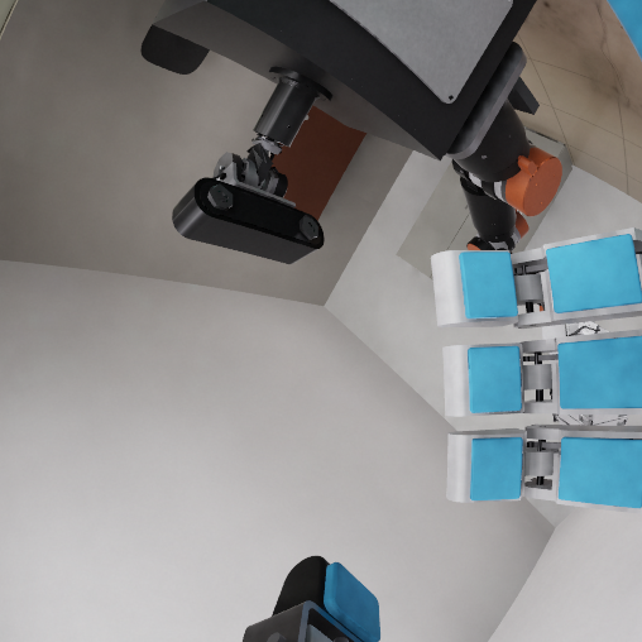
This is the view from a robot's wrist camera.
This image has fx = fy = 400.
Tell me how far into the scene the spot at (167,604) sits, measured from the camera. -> 112.2 cm
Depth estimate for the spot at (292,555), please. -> 161.2 cm
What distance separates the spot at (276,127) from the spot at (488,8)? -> 26.6 cm
